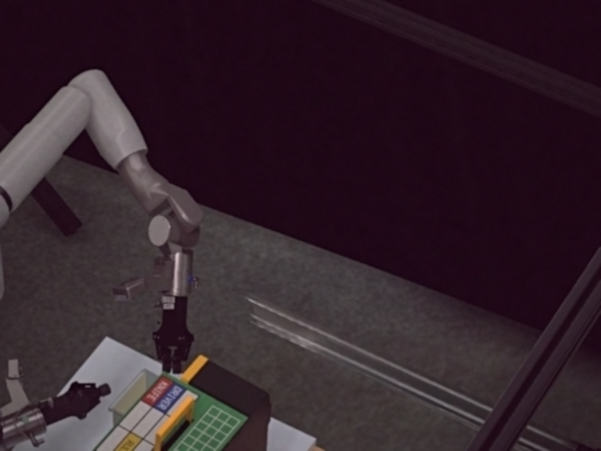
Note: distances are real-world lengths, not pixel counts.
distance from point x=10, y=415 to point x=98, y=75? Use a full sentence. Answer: As the crow flies, point x=10, y=415 to point x=98, y=75 is 0.68m.
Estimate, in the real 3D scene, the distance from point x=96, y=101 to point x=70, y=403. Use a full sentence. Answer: A string stretched from point x=96, y=101 to point x=70, y=403 would measure 0.58m.
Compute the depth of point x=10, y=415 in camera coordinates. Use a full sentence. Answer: Point x=10, y=415 sits 4.40m from the camera.
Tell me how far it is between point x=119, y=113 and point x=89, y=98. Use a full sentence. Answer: A string stretched from point x=119, y=113 to point x=89, y=98 would measure 0.06m.
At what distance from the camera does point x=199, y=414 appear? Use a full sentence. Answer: Point x=199, y=414 lies at roughly 4.28m from the camera.
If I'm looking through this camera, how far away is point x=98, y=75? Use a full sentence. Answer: From the viewpoint of this photo, point x=98, y=75 is 4.51m away.
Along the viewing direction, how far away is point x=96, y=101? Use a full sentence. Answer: Point x=96, y=101 sits 4.48m from the camera.
